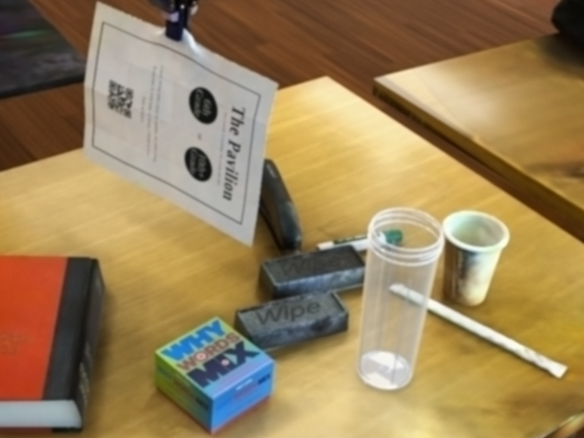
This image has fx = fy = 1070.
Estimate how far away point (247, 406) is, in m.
1.121
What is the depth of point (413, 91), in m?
1.756
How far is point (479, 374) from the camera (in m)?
1.207
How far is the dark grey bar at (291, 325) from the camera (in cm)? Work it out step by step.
True size ≈ 5.6 cm
Opposite edges: (285, 298), (296, 343)
Size in the image = √((296 − 285)² + (343 − 298)²) = 46 px
Depth = focal length × true size ÷ size in the image = 1070 × 5.6 ÷ 46 = 130.3 cm
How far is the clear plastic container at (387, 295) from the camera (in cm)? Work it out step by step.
True size ≈ 20.6 cm
Opposite edges: (391, 391), (408, 208)
Size in the image = √((408 − 391)² + (391 − 208)²) = 184 px
Depth = focal length × true size ÷ size in the image = 1070 × 20.6 ÷ 184 = 119.8 cm
